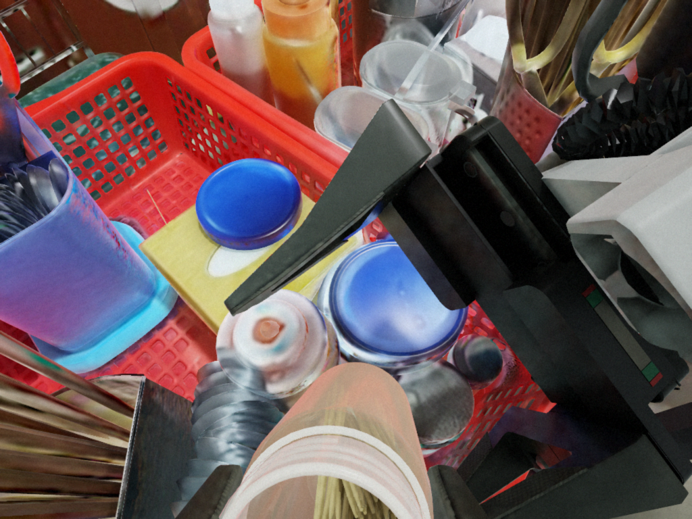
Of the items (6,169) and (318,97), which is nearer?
(6,169)

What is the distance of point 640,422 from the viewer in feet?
0.407

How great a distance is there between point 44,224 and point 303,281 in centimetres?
16.4

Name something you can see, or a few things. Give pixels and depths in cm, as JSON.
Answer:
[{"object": "red basket", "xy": [149, 85], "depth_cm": 44.1}]

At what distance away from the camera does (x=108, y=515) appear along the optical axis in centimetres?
16.4

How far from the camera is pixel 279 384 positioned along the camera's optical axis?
211 millimetres

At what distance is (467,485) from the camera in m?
0.154

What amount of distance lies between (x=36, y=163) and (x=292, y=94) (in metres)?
0.219

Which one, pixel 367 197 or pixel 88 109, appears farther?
pixel 88 109

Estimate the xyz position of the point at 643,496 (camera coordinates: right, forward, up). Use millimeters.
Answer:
(83, 122, -66)

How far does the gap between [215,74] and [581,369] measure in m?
0.387

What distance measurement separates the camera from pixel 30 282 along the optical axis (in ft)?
0.954

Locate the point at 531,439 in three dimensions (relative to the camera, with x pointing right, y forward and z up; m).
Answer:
(0.066, 0.156, -0.064)

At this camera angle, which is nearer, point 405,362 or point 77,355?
point 405,362

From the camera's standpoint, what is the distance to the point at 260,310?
0.727 ft

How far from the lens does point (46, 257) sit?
0.938ft

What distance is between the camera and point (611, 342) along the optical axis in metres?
0.127

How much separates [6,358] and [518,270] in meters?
0.442
